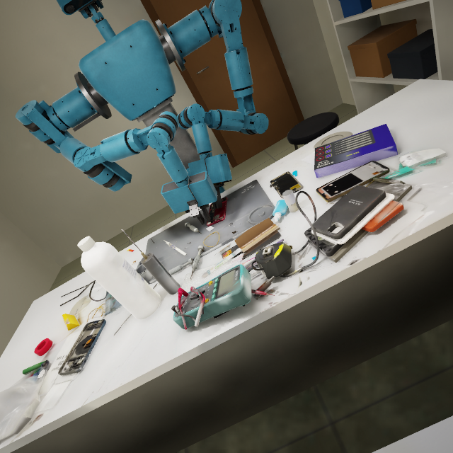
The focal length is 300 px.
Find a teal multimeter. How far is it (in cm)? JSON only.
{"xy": [232, 289], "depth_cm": 56.3}
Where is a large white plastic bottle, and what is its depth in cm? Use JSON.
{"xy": [99, 267], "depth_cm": 64.1}
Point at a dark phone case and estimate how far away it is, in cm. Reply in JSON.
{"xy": [345, 206], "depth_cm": 62.8}
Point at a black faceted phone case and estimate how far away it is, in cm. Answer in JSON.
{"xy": [327, 250], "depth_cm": 58.0}
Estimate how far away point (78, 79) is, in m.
1.015
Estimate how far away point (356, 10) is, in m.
1.832
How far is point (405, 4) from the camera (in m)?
1.437
